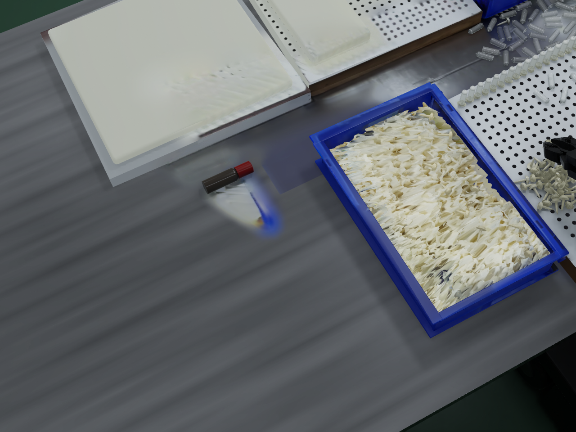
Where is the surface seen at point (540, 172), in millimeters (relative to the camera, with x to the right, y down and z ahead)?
(605, -105, 1883)

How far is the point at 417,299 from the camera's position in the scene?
169.5cm

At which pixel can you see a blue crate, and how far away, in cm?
(366,222), 179.1 cm

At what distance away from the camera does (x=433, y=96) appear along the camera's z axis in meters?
1.968

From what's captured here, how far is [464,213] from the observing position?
1820 mm

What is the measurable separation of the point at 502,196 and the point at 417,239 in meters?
0.238

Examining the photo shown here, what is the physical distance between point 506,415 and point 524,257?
0.807m

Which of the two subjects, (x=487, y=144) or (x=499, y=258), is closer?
(x=499, y=258)

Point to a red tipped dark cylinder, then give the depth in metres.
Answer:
[214,181], 1.941 metres

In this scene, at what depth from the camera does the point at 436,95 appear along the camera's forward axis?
1.962 meters

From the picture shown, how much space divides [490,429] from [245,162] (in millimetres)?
1123

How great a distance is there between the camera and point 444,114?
1955 millimetres

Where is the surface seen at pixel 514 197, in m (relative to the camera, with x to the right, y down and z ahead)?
(0.522, -0.043, 1.810)

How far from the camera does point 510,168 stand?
75.24 inches

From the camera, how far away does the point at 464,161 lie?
189.0 centimetres

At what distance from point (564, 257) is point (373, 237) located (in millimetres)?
433

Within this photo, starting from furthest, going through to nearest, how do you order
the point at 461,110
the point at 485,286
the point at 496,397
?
the point at 496,397 > the point at 461,110 > the point at 485,286

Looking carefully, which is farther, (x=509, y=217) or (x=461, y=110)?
(x=461, y=110)

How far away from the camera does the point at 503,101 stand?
2.020m
